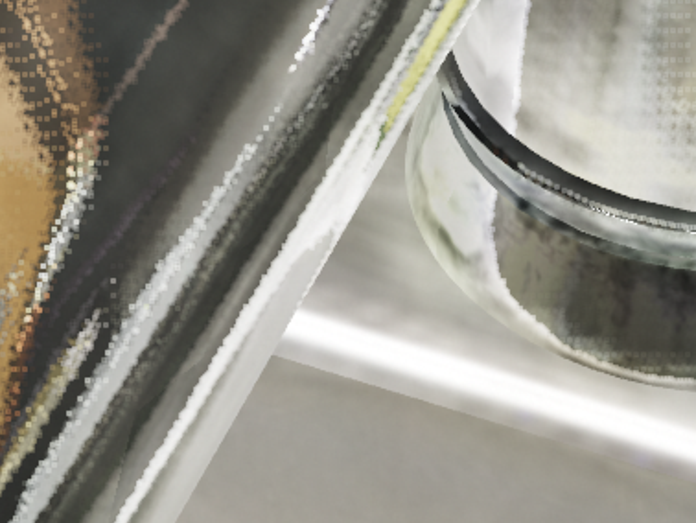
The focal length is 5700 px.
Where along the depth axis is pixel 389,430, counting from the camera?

58.6 cm

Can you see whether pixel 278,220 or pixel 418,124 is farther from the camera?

pixel 418,124

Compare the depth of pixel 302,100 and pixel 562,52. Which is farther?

pixel 562,52

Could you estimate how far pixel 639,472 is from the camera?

57.7 cm

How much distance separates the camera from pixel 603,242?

57.4 cm

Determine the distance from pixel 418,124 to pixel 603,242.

3.3 cm

